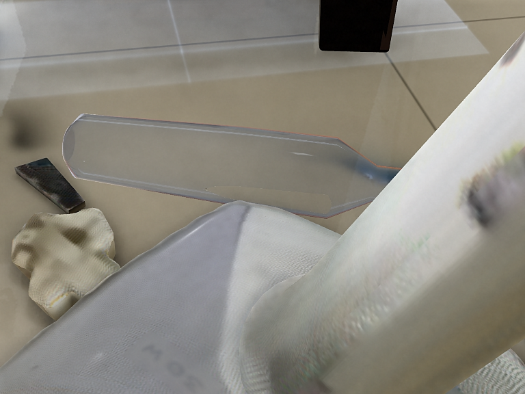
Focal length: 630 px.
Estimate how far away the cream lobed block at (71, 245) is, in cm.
41.6
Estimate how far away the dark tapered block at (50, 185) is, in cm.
47.2
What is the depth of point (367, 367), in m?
0.239
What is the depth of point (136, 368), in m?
0.308
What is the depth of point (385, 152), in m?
0.509
